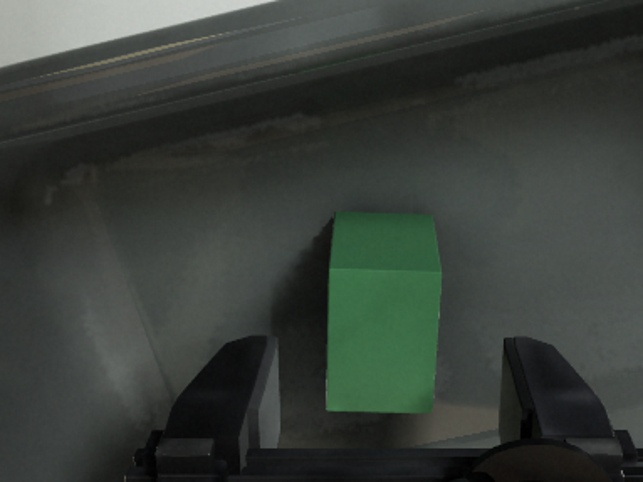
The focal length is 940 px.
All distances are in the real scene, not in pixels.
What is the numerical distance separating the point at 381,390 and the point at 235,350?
40mm

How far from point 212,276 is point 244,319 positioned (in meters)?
0.015

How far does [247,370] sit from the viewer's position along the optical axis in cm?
19.7

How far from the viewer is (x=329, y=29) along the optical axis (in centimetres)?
16.4

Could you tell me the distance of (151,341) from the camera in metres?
0.266

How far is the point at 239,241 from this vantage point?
0.829 ft

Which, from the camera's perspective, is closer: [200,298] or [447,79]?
[447,79]

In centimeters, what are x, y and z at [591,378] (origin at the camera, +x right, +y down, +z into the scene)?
(7.7, 3.9, 26.4)

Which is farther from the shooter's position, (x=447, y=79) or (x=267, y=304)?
(x=267, y=304)

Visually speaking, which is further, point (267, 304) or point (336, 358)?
point (267, 304)

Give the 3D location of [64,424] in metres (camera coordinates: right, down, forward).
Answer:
(-0.066, 0.047, 0.247)

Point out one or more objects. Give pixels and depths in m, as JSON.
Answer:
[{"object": "green block", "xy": [368, 313], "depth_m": 0.217}]

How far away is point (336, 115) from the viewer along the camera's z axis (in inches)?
9.33

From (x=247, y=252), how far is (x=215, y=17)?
9.6 cm

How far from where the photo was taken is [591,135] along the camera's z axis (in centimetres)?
23.6

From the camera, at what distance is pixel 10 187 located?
0.765 ft

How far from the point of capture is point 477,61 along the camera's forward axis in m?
0.227

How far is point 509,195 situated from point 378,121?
4.0 cm
